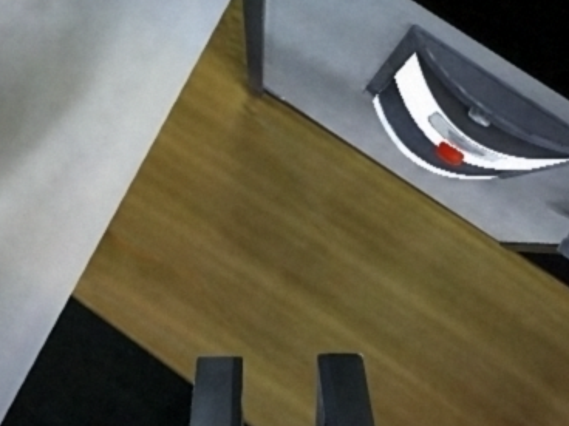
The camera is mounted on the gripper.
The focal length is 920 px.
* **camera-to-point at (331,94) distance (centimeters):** 72.2
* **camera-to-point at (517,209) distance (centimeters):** 69.4
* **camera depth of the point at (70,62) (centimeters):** 20.3
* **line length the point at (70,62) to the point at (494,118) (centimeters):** 27.3
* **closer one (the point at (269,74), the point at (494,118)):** point at (494,118)
